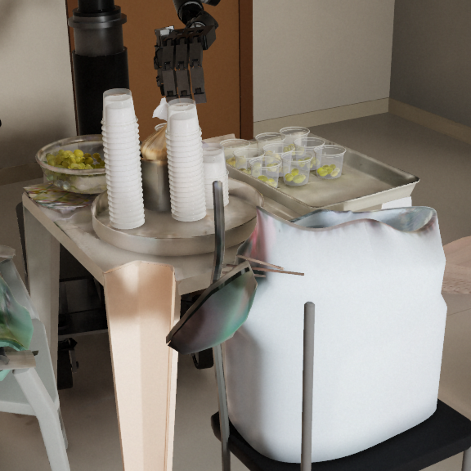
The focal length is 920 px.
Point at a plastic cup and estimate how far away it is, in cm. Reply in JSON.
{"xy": [183, 111], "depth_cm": 186.4}
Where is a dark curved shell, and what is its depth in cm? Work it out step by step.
Pixel: (236, 290)
Edge pixels: (182, 354), (254, 273)
Size in the image = √((254 - 182)² + (354 - 273)²) = 108 px
Actual size ≈ 16.6 cm
Depth = focal length · actual size / size in the image = 920 · 16.6 / 108 = 141.4 cm
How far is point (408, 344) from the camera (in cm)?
162.8
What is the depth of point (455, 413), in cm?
175.8
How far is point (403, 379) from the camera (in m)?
1.66
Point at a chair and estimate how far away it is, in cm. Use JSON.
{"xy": [426, 439], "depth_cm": 169.1}
